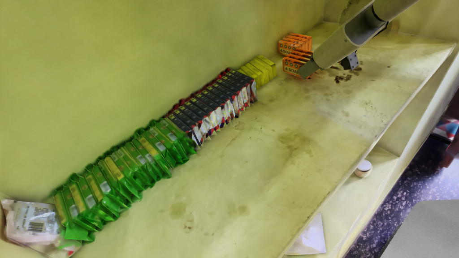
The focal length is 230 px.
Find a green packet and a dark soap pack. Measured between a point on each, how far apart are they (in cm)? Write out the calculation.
Green packet: at (176, 130), depth ~ 46.1 cm
Dark soap pack: at (186, 104), depth ~ 50.6 cm
Difference across the image ~ 5.8 cm
Depth difference = 50.6 - 46.1 = 4.5 cm
Total distance = sqrt(difference across the image**2 + depth difference**2) = sqrt(5.8**2 + 4.5**2) = 7.3 cm
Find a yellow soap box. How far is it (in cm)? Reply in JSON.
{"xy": [268, 62], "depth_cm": 58.2}
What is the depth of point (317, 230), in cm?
73.8
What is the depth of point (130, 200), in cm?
42.4
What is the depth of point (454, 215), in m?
0.808
